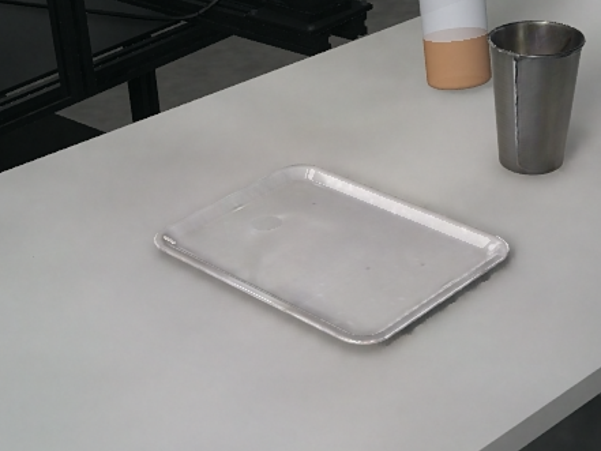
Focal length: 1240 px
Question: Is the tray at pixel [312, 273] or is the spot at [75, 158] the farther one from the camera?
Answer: The spot at [75, 158]

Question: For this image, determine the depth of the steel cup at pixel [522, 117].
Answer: 1109 mm

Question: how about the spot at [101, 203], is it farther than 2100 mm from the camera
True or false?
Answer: False

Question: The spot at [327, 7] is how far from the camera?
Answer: 1533 mm

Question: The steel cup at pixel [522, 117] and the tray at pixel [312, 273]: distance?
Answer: 255 mm

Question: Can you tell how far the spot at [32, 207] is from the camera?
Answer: 1139 mm

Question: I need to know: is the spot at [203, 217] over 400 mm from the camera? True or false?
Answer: True

